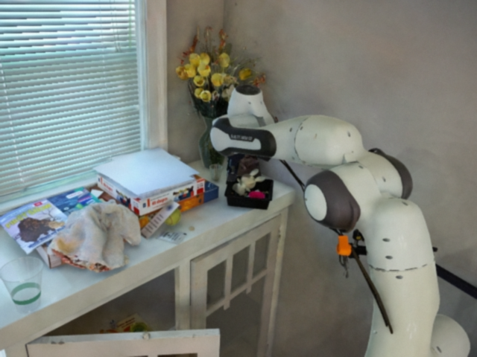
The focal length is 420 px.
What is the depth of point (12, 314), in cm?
98.9
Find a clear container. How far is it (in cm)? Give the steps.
Location: (22, 275)
Edges: (21, 257), (21, 313)
Size in pixels = 313 - 257 = 56 px
True size ≈ 13.0 cm
Distance from the camera = focal length · true size / size in pixels = 420 · 13.0 / 56 = 97.5 cm
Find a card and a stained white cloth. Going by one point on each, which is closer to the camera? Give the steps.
Card: pixel (149, 230), depth ≈ 132.1 cm
Stained white cloth: pixel (90, 238), depth ≈ 111.2 cm
Depths: 111.2 < 132.1
Answer: stained white cloth
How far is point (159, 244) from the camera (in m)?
1.283
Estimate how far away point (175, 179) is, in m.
1.418
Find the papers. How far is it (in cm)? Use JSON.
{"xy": [156, 169], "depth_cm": 148.2}
